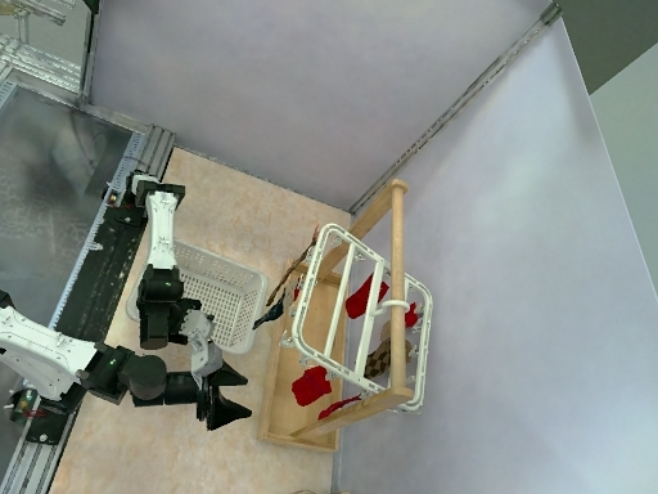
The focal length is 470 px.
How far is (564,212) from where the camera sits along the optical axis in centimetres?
95.7

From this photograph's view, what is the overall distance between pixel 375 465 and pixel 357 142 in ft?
3.29

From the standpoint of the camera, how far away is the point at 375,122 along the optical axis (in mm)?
1541

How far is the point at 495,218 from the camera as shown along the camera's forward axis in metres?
1.14

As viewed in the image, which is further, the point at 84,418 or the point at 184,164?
the point at 184,164

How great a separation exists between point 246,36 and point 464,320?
37.95 inches

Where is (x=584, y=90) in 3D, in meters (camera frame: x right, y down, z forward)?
(0.549, -0.337, 1.013)

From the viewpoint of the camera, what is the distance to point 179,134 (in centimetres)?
165.8

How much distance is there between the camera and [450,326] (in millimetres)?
1167

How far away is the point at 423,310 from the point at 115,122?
45.74 inches

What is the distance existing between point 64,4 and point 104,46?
1.264 ft

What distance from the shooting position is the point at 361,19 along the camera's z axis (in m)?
1.25

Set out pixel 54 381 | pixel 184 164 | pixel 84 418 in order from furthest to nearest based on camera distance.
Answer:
1. pixel 184 164
2. pixel 84 418
3. pixel 54 381

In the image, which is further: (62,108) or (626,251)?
(62,108)

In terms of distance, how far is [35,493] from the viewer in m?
1.04

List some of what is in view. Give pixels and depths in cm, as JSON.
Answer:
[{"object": "white clip hanger", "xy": [413, 409], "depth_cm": 106.7}, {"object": "red sock", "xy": [303, 386], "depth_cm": 113.5}, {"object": "white plastic basket", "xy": [240, 347], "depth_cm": 130.3}, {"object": "navy sock", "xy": [287, 297], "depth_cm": 108.3}]

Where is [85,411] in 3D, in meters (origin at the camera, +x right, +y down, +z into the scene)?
(-0.589, 0.396, 1.152)

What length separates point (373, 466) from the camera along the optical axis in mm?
1273
